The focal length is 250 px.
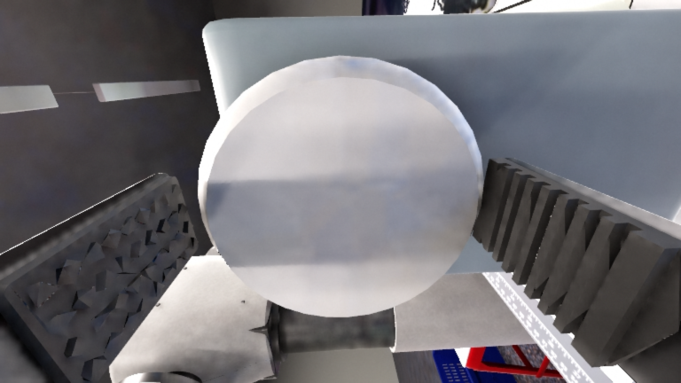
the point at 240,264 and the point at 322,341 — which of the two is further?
the point at 322,341

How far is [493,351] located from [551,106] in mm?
1930

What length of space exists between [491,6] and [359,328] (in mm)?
561

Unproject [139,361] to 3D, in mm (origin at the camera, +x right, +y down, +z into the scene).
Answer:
(-348, 294, 439)

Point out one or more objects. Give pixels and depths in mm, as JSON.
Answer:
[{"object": "sewing machine handwheel", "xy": [361, 161], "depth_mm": 55}]

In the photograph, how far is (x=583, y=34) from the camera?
0.274 feet

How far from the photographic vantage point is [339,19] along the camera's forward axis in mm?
80

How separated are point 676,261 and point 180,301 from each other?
25.06 inches

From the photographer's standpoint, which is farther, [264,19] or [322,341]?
[322,341]

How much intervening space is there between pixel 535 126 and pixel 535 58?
0.079 ft

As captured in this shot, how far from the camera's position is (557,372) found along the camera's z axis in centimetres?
98.8

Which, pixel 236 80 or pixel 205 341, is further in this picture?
pixel 205 341

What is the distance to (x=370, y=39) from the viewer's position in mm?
81

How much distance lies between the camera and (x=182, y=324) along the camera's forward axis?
471 millimetres

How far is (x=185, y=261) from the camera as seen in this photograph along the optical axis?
2.63 inches

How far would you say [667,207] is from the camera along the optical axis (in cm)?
11.3

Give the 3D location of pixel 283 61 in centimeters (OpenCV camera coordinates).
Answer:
(-1.9, -4.2, 8.3)

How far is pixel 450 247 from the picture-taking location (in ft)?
0.220
